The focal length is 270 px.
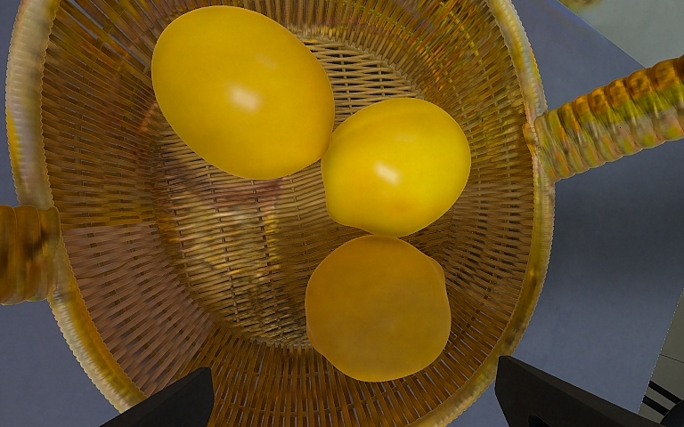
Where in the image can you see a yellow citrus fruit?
(373, 298)

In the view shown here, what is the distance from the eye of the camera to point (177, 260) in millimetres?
169

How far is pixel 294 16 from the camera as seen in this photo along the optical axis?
0.555 feet

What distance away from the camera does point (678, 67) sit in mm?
85

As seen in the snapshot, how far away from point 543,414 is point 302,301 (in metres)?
0.146

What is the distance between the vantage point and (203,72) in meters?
0.099

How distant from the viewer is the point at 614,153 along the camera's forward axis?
10.6 cm

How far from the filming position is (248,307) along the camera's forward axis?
180 millimetres

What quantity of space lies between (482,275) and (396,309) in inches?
3.25

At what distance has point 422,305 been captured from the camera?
119 millimetres

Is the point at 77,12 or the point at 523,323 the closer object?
the point at 77,12

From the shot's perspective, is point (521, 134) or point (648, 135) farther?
point (521, 134)

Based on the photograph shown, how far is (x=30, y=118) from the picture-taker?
0.091 m

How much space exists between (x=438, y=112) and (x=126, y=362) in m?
0.178

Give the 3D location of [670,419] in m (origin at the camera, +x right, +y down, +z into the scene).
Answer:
(0.847, 0.532, 0.687)

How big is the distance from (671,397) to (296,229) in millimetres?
1371

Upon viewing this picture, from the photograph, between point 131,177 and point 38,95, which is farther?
point 131,177

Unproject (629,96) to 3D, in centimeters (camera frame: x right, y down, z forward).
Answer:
(10.5, -4.3, 9.7)
